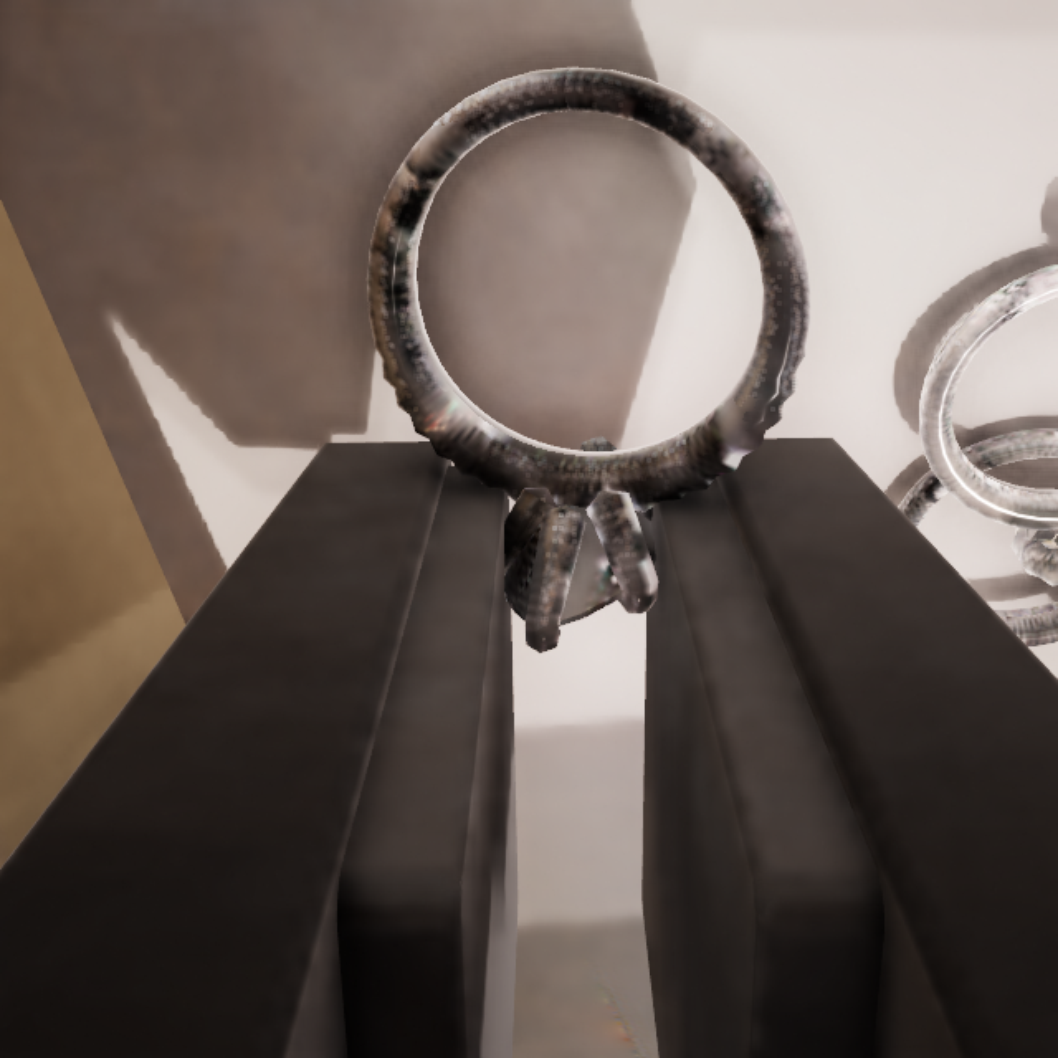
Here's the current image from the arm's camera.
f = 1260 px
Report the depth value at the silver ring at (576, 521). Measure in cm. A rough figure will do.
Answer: 6 centimetres
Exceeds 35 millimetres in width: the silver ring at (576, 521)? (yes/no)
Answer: no
